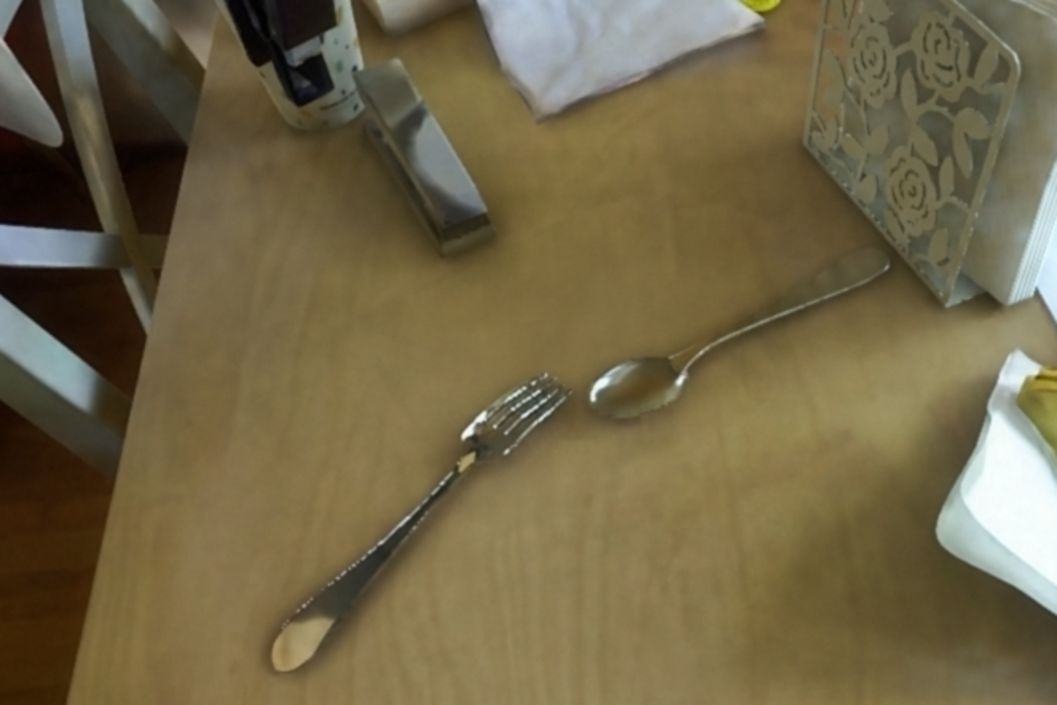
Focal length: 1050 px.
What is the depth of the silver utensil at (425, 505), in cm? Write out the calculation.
Physical size: about 20.5 cm
Edges: (272, 662), (550, 379)
Size in pixels = sqrt((550 - 272)^2 + (662 - 379)^2) = 397 px
Distance from the camera = focal length * physical size / size in pixels = 1050 * 20.5 / 397 = 54.2 cm
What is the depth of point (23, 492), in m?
1.483
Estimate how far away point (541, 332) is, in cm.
60.5
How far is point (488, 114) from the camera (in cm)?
70.4
